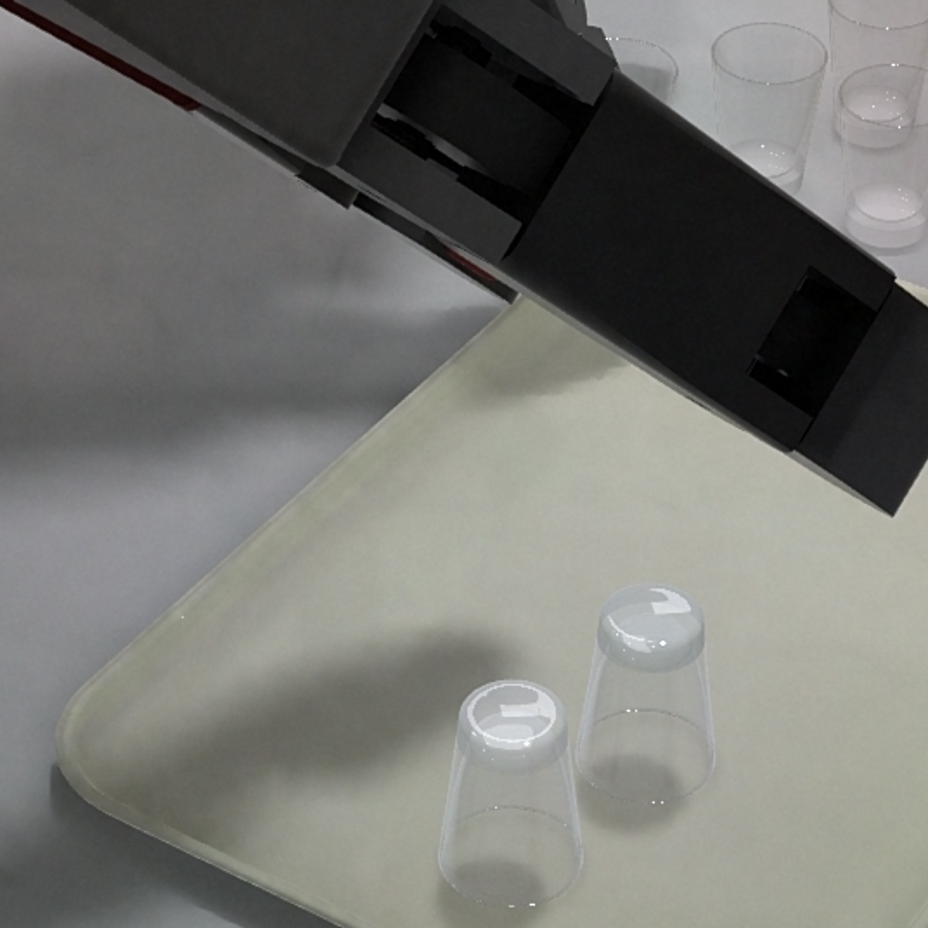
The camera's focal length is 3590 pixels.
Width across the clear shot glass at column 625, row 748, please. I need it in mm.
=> roughly 28 millimeters
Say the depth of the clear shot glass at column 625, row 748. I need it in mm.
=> 827 millimeters or so.
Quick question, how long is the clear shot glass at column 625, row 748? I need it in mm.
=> Estimated 52 millimeters.
